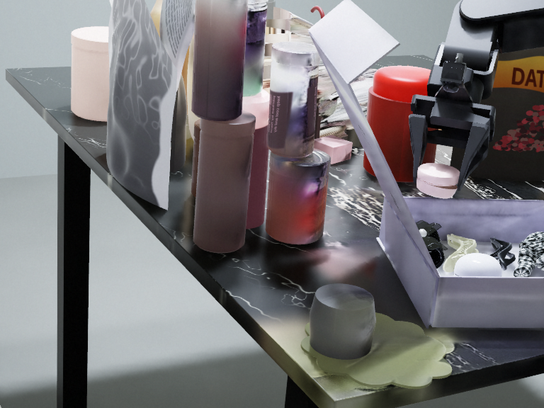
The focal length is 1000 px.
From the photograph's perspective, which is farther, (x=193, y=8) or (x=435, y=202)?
(x=435, y=202)

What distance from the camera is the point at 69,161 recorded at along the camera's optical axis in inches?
72.46

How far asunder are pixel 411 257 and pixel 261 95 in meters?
0.269

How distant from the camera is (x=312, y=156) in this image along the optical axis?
1.194 meters

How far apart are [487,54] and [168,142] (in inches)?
16.23

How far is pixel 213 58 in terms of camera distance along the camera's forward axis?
3.524 feet

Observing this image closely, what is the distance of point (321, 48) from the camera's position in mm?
1048

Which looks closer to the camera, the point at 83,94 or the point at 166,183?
the point at 166,183

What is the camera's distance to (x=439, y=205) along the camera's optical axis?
4.026ft

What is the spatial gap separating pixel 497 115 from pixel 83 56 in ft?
2.096

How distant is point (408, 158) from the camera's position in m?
1.421

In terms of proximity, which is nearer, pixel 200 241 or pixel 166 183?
pixel 200 241

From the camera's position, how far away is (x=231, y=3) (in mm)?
1055

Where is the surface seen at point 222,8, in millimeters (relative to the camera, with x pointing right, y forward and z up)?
(-53, 1055, 207)

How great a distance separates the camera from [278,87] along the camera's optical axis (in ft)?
3.781

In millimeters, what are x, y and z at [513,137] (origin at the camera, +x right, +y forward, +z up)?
(352, 1457, 97)

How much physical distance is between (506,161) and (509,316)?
481 mm
